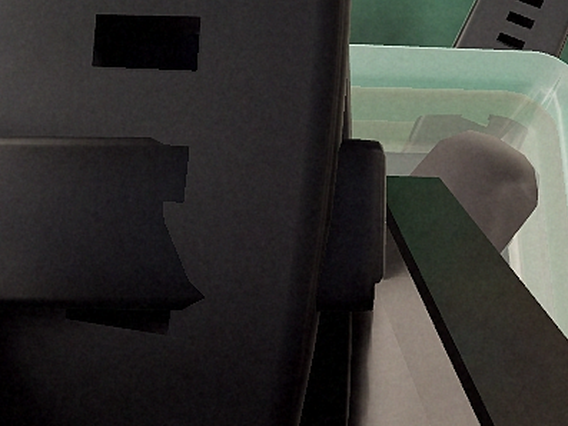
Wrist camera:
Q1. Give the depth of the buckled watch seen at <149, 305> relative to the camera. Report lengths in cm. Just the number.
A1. 5.8

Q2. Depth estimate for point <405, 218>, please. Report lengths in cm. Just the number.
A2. 6.9

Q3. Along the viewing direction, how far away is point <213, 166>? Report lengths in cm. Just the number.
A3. 5.9

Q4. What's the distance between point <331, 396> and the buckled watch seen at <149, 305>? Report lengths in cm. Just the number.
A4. 1.2

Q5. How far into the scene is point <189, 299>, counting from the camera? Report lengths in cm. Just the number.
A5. 5.9

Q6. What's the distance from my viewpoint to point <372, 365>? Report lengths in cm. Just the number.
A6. 6.0

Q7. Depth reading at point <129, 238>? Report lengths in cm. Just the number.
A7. 5.8

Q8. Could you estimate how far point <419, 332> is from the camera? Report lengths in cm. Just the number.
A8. 5.6

